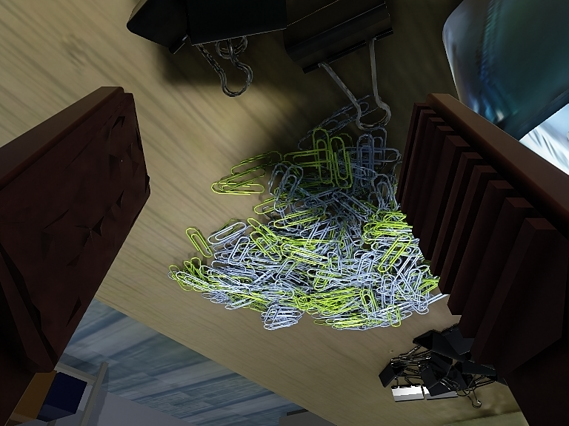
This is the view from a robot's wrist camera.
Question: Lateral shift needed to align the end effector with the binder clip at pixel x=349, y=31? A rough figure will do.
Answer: right: 3 cm

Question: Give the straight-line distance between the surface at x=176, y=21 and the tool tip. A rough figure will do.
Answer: 11 cm

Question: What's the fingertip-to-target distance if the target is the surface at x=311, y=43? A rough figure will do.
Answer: 10 cm

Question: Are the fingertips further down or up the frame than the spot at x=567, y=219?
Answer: up

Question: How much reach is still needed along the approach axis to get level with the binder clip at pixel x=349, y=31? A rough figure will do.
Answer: 10 cm

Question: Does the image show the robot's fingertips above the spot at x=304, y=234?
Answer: yes

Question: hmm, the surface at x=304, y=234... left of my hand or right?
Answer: right

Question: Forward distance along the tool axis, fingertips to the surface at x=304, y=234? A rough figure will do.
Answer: 13 cm

